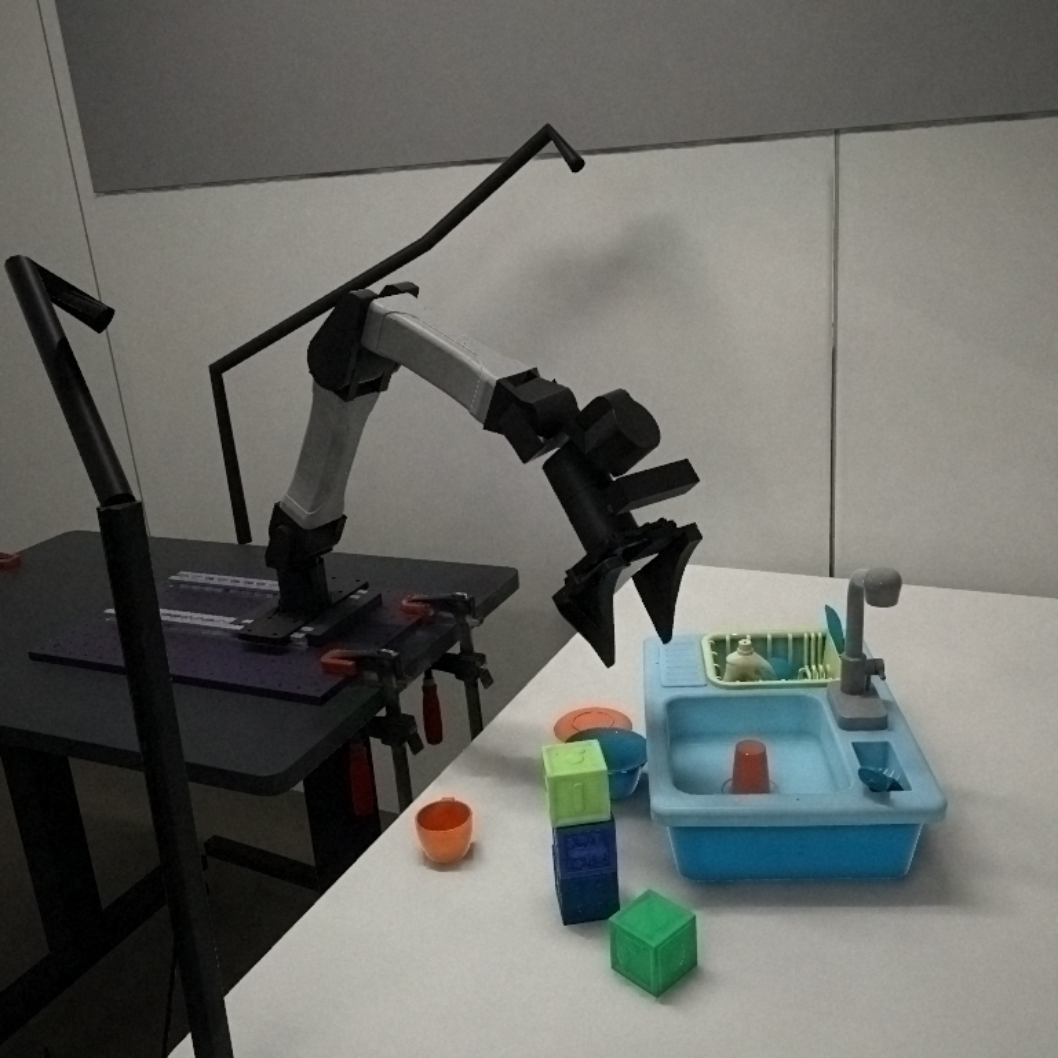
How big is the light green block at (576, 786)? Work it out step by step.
Physical size ≈ 7.3 cm
Endpoints: (570, 742), (581, 823)
Apparent size = sqrt((581 - 570)^2 + (823 - 742)^2) = 82 px
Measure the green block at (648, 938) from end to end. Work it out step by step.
Physical size ≈ 8.5 cm
Endpoints: (613, 914), (693, 968)
Apparent size = sqrt((693 - 613)^2 + (968 - 914)^2) = 97 px
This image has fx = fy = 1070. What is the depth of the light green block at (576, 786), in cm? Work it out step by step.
Depth = focal length * physical size / apparent size = 1070 * 7.3 / 82 = 95.3 cm
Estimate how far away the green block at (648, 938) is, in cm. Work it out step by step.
Depth = focal length * physical size / apparent size = 1070 * 8.5 / 97 = 93.8 cm
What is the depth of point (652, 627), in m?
1.595
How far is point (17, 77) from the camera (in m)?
2.126
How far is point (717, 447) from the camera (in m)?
1.739
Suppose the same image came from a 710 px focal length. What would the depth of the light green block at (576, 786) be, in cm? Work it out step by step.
Depth = focal length * physical size / apparent size = 710 * 7.3 / 82 = 63.2 cm
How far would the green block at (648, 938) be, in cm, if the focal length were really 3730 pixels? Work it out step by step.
Depth = focal length * physical size / apparent size = 3730 * 8.5 / 97 = 326.9 cm
